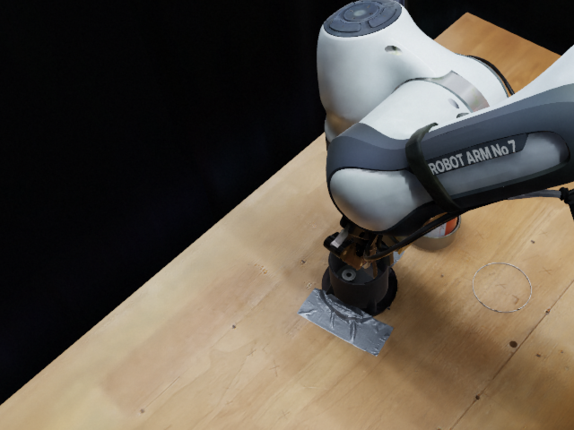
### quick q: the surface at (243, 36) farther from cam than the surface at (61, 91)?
Yes.

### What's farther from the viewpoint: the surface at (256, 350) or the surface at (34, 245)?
The surface at (34, 245).

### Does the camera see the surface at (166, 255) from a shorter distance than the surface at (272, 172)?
Yes.

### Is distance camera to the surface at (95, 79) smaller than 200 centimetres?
Yes.

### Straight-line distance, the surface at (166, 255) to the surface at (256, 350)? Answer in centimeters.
51.4 centimetres.

